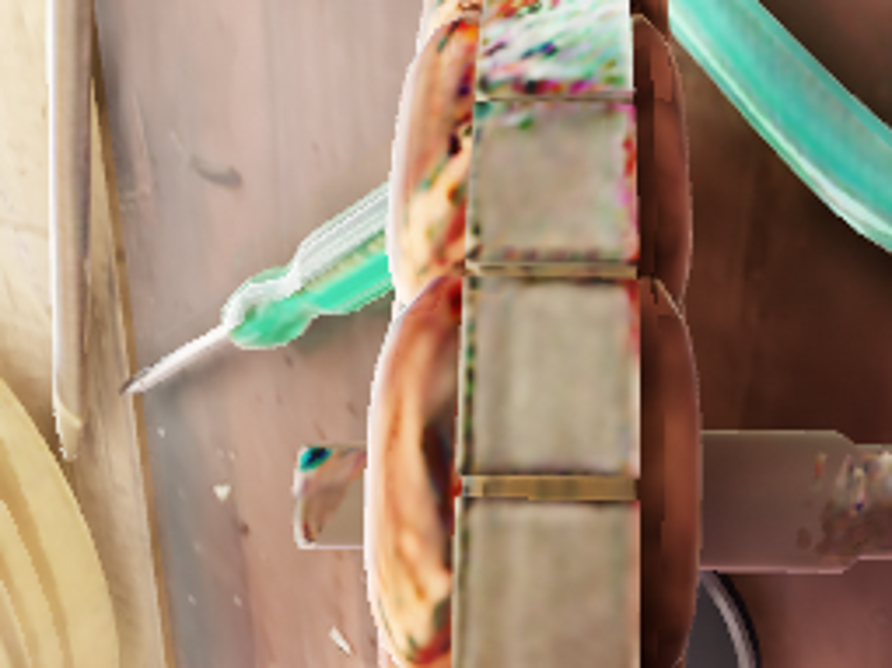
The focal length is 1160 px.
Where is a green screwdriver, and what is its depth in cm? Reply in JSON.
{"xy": [274, 313], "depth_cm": 22.9}
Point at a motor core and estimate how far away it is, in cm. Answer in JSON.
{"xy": [487, 487], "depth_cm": 7.8}
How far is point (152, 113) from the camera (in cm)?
25.2
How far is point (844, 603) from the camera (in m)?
0.188
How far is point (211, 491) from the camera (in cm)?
28.2
